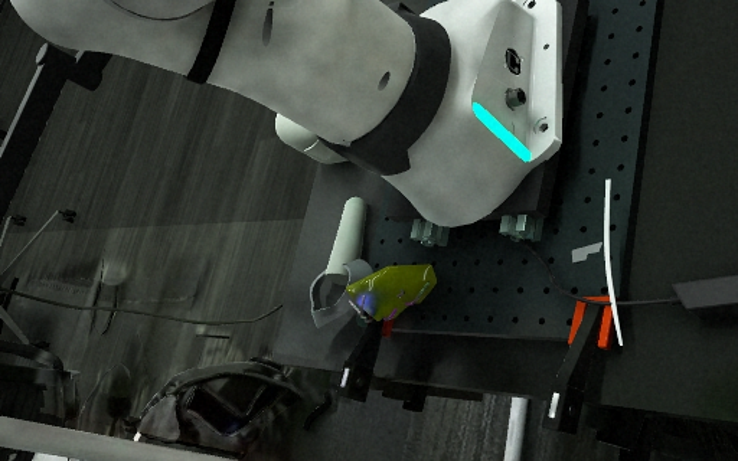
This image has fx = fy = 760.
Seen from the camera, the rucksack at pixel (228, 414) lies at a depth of 199.9 centimetres.
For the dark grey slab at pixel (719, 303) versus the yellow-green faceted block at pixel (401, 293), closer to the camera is the dark grey slab.
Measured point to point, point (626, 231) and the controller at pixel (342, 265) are 29.9 centimetres apart.
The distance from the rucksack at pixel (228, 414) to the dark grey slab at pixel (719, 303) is 167.7 centimetres.
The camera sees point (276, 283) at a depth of 231.5 centimetres.
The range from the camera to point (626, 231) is 57.9 centimetres.
